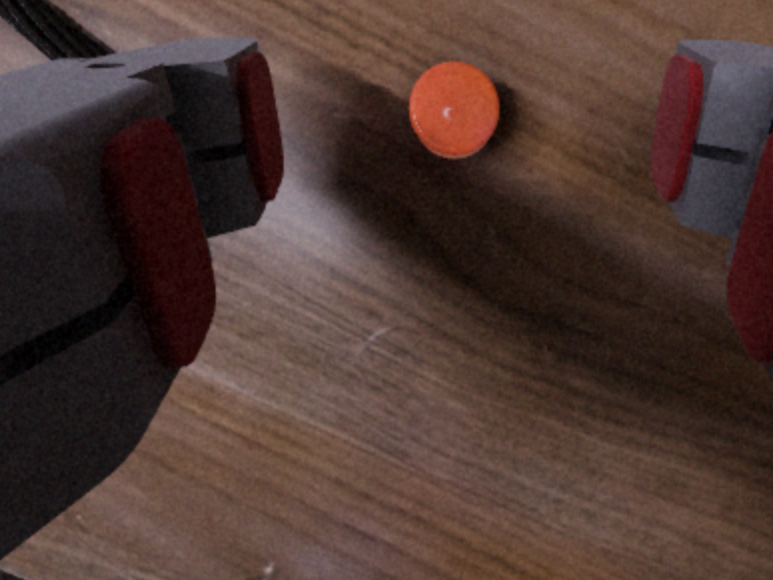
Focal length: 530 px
Operator: Width across the orange cap, please. Report lengths in centimetres.
Robot: ~2.6cm.
